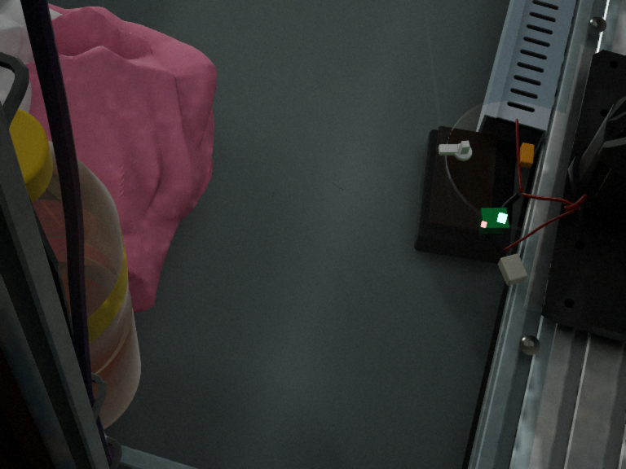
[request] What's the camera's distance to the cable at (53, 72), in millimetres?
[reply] 243 mm.
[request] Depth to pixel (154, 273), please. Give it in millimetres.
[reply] 660 mm.
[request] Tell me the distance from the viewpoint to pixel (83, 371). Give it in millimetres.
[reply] 405 mm.
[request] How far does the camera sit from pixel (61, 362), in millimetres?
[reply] 357 mm.
